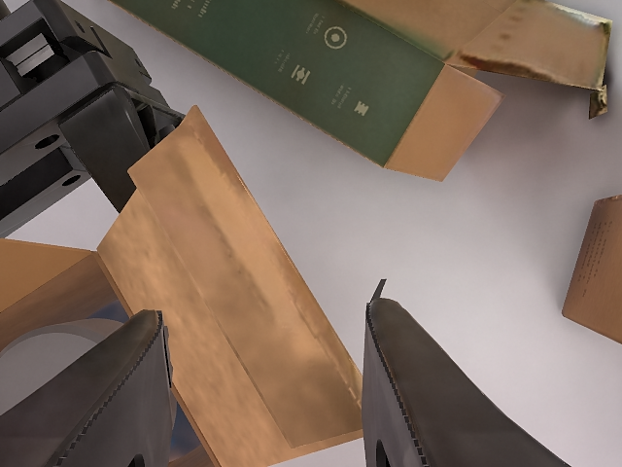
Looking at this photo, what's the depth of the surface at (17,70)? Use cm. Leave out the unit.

16.8

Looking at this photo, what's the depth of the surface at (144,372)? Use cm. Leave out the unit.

7.4

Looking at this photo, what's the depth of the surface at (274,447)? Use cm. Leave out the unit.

12.4

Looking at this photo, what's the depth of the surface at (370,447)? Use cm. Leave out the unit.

8.0

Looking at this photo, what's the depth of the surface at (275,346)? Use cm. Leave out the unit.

9.5

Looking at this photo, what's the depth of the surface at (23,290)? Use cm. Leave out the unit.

14.8

